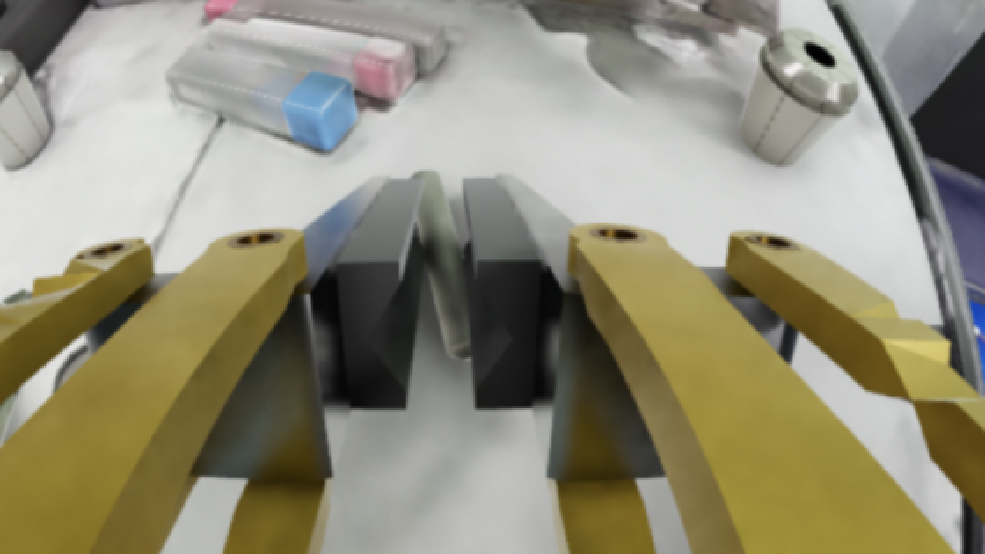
**Question:** Do I correct left or right to get aligned with the silver collet at <808, 85>? Tell me briefly.
**Answer:** The silver collet at <808, 85>? right.

**Question:** I'd like to know the vertical offset, gripper frame, from my fingers' line to the rectangular plastic container at <373, 18>. Tell me briefly.
**Answer:** Approximately 55 millimeters up.

**Question:** What planar nudge makes the fingers point straight at the clear storage tube at <234, 92>? Tell me briefly.
**Answer:** Move 60 millimeters left and 33 millimeters up.

